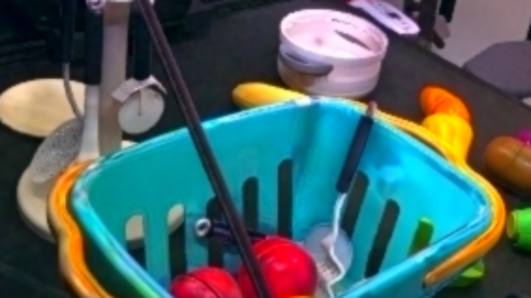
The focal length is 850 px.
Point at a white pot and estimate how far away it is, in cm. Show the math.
Location: (318, 49)
Endpoints: (279, 49), (382, 59)
Span in the image = sqrt((382 - 279)^2 + (59 - 49)^2) = 103 px
True span: about 10.8 cm
Distance from the camera = focal length * true span / span in the image = 850 * 10.8 / 103 = 89.1 cm
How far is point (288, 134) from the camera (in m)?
0.63
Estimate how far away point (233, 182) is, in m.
0.60
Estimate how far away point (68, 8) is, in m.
0.61
